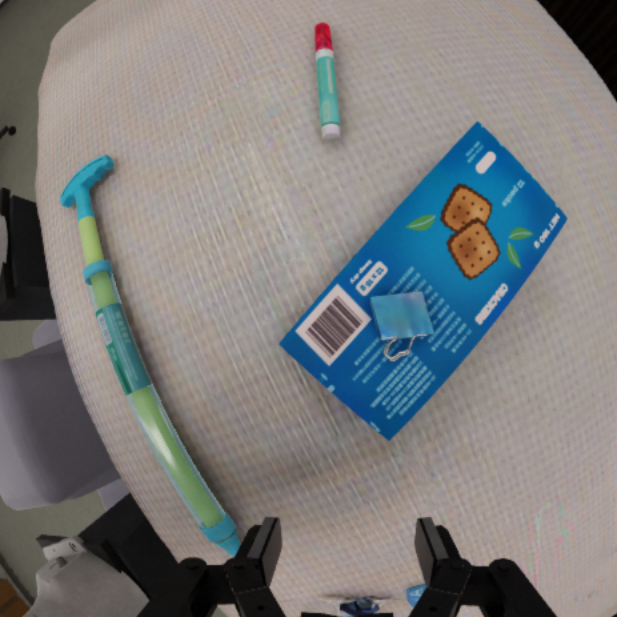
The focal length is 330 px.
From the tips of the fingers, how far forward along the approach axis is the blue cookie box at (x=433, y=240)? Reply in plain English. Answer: The forward offset of the blue cookie box at (x=433, y=240) from the gripper's fingertips along the tool axis is 2.0 in.
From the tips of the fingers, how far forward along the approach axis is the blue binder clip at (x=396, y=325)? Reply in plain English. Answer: The forward offset of the blue binder clip at (x=396, y=325) from the gripper's fingertips along the tool axis is 1.9 in.
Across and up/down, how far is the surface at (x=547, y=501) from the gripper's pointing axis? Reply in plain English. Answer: Aligning the claw with the surface at (x=547, y=501) in the gripper's own frame takes 8.1 in right and 3.2 in down.
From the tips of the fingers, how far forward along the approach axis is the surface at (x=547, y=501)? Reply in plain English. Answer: The forward offset of the surface at (x=547, y=501) from the gripper's fingertips along the tool axis is 4.6 in.
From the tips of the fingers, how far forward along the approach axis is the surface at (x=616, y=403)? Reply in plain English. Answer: The forward offset of the surface at (x=616, y=403) from the gripper's fingertips along the tool axis is 4.4 in.
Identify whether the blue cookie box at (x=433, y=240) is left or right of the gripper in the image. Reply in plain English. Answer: Compared with the jaws, the blue cookie box at (x=433, y=240) is off to the right.
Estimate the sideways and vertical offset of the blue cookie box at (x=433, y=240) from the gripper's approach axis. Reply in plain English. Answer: The in-plane displacement from the gripper axis to the blue cookie box at (x=433, y=240) amounts to 2.1 in right and 6.3 in up.
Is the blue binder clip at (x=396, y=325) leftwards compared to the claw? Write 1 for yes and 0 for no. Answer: 0
